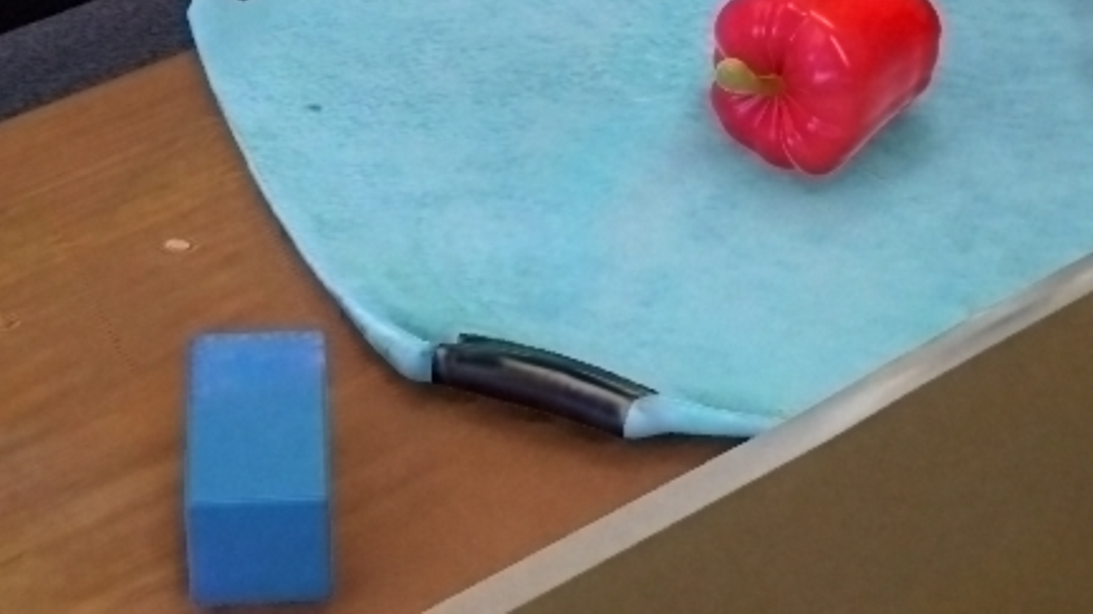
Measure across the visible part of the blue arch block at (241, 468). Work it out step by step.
True span ≈ 3.0 cm
Endpoints: (187, 470), (327, 466)
Span in pixels = √((327 − 187)² + (470 − 466)²) = 140 px
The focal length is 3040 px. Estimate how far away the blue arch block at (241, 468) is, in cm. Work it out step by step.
Depth = focal length × true span / span in pixels = 3040 × 3.0 / 140 = 65.1 cm
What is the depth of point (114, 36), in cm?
221.6
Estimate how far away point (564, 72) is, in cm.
83.5
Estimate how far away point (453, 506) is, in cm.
67.9
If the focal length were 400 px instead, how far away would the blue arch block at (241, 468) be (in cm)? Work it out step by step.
Depth = focal length × true span / span in pixels = 400 × 3.0 / 140 = 8.6 cm
